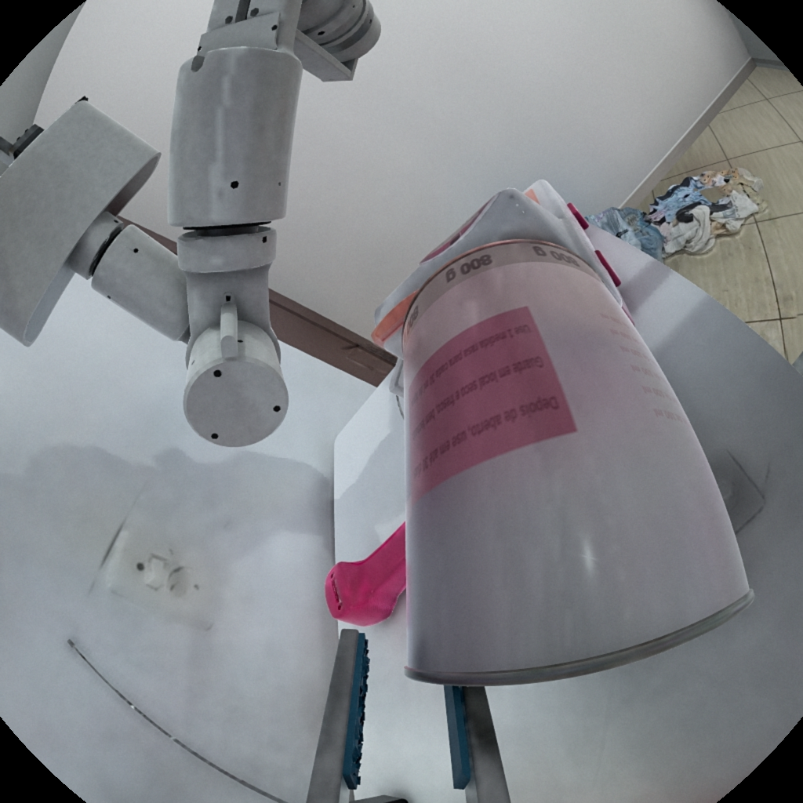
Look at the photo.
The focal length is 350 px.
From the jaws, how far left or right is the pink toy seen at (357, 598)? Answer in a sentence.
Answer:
I need to move sideways to line up with the pink toy seen at (357, 598), and the move is 0.038 m to the left.
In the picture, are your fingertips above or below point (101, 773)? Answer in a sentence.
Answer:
The fingertips appear above point (101, 773) in the picture.
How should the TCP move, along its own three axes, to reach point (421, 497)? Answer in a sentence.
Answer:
The hand-frame displacement from the fingertips to point (421, 497) is 0.005 m to the right, 0.051 m up and 0.021 m forward.
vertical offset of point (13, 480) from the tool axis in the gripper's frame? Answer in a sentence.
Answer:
In gripper coordinates, the vertical correction needed to align with point (13, 480) is 0.012 m down.
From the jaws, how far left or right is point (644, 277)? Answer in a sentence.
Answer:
I need to move sideways to line up with point (644, 277), and the move is 0.168 m to the right.
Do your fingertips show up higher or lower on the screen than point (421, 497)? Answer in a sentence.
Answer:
In the photo, the fingertips appear lower than point (421, 497).
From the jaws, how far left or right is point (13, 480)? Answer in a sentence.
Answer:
I need to move sideways to line up with point (13, 480), and the move is 0.384 m to the left.
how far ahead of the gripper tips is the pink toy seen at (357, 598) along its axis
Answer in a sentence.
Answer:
Looking down the gripper's axis, the fingertips are behind the pink toy seen at (357, 598) by 0.133 m.
